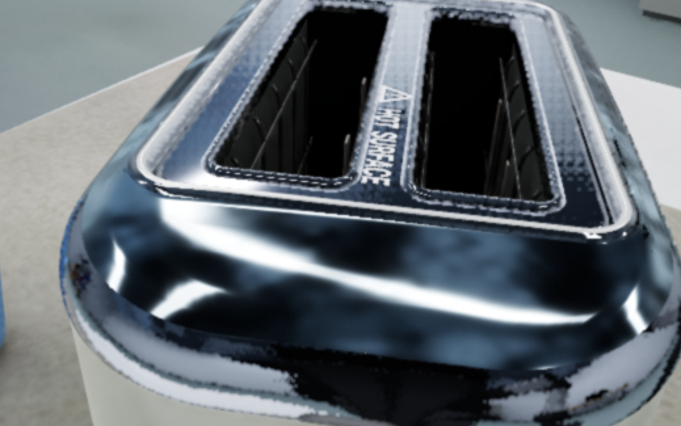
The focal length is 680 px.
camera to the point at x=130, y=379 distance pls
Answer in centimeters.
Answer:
13.9 centimeters
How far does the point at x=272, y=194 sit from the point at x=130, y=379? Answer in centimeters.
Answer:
4.9 centimeters
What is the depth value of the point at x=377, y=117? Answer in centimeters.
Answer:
20.0 centimeters
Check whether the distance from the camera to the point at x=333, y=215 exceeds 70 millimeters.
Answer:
yes
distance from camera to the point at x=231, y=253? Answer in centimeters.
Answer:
14.6 centimeters
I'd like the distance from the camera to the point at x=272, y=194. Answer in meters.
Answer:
0.160 meters
